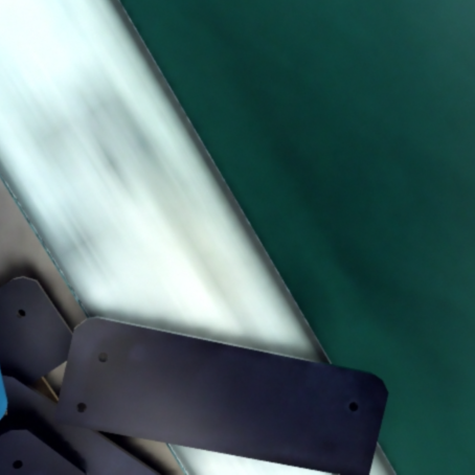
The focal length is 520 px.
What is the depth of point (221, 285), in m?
0.136
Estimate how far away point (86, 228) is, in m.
0.132
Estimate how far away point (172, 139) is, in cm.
13.3
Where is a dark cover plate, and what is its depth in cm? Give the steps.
Pixel: (316, 410)
Endpoints: (65, 367), (379, 431)
Size in the image = √((379 − 65)² + (431 − 367)²) = 320 px
True size ≈ 8.4 cm
Depth = focal length × true size / size in the image = 520 × 8.4 / 320 = 13.7 cm
